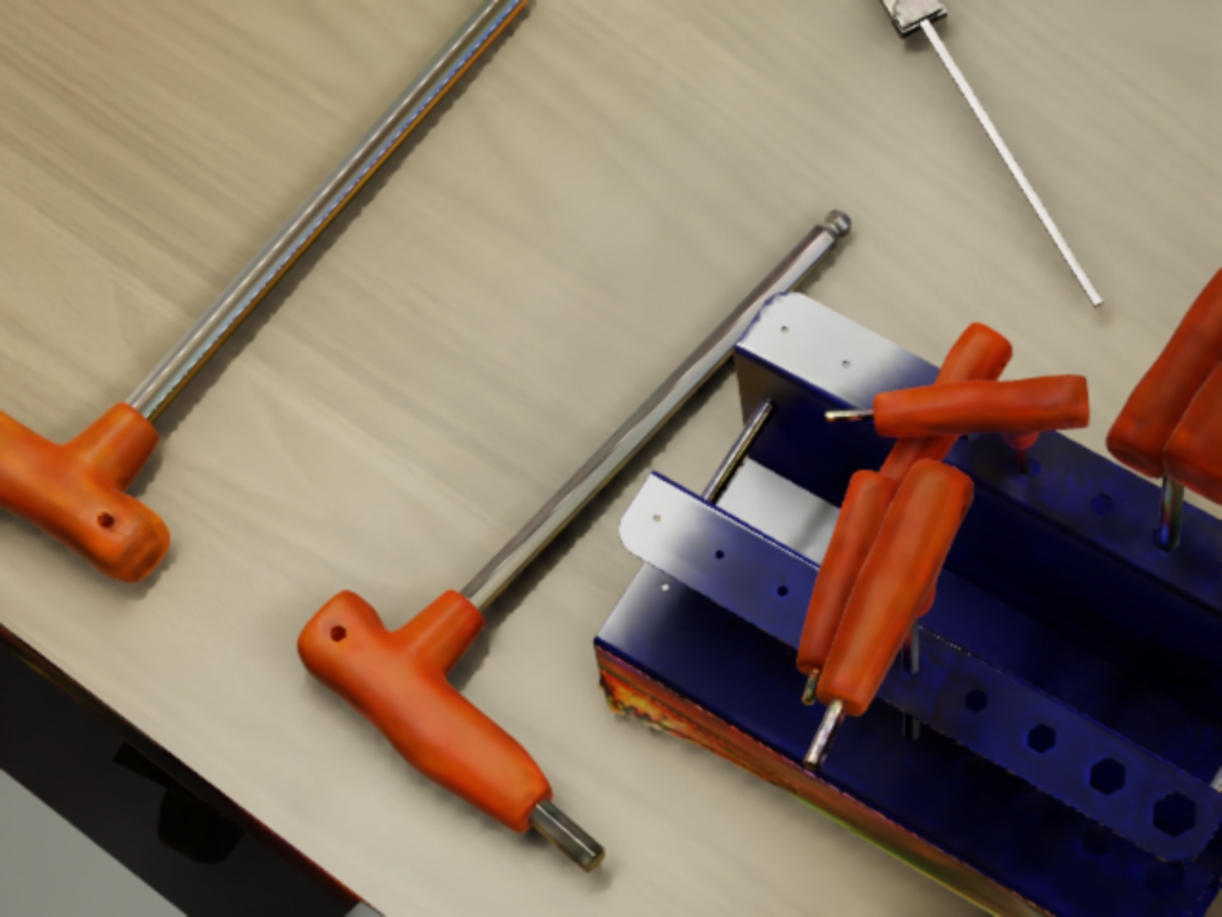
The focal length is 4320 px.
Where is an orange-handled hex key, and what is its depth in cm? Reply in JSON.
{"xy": [942, 503], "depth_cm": 114.6}
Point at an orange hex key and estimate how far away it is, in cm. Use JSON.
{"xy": [413, 679], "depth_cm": 128.1}
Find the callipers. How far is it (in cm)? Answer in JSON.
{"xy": [905, 12], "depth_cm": 136.3}
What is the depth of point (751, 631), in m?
1.266
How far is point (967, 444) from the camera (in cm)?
123.0
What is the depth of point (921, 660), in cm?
120.8
